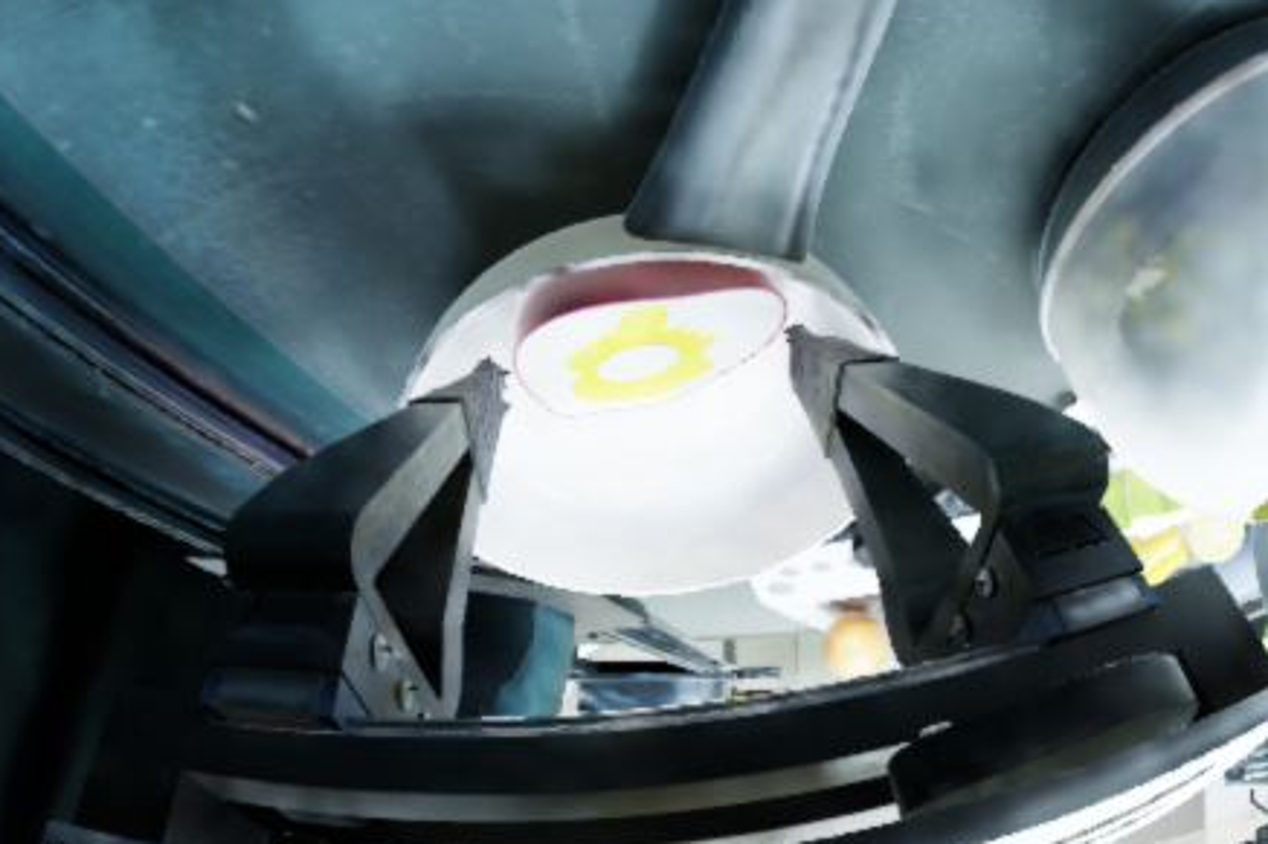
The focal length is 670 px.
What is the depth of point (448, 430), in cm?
11.5
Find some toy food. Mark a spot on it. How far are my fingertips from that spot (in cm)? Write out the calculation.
Where the fingertips would meet: pixel (647, 360), depth ≈ 15.1 cm
Toy food: pixel (625, 314), depth ≈ 11.2 cm
Forward = object depth - fingertip depth = 11.2 - 15.1 = -3.9 cm
Right of the fingertips ≈ -0.5 cm
Down from the fingertips ≈ -0.6 cm
Total distance = sqrt(forward^2 + right^2 + down^2) = sqrt((-3.9)^2 + (-0.5)^2 + (-0.6)^2) = 4.0 cm
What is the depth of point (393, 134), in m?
0.12
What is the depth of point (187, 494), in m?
0.32
